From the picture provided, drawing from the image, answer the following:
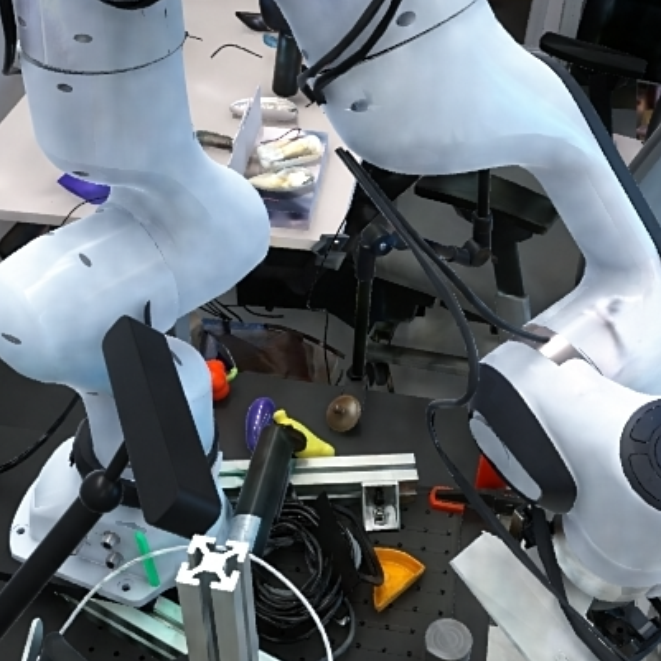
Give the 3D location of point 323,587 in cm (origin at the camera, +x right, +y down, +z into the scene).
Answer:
(-0.6, 25.4, 96.3)

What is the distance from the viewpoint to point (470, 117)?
52.2 cm

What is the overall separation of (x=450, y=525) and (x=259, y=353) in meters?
0.828

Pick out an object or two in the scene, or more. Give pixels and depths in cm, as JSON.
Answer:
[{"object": "black cylinder", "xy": [267, 483], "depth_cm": 101.2}, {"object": "coiled black cable", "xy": [332, 609], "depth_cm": 94.5}, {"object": "gray cylinder", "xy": [440, 646], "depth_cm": 88.7}]

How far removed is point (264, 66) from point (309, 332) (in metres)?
0.867

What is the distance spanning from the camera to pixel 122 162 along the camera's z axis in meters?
0.664

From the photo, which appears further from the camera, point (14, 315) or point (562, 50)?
point (562, 50)

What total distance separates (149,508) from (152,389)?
8.2 centimetres

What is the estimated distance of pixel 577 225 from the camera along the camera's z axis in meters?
0.629

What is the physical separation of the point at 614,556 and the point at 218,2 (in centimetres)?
162.5

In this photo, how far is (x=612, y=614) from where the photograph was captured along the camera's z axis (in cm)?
74.7

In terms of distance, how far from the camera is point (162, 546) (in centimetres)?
91.2

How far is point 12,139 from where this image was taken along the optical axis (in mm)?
1506

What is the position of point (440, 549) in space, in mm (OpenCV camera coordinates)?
(119, 236, 1045)

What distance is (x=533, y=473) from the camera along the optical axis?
59.6 centimetres

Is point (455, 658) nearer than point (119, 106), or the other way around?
point (119, 106)

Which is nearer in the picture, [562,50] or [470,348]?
[470,348]

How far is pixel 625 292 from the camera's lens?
62.5cm
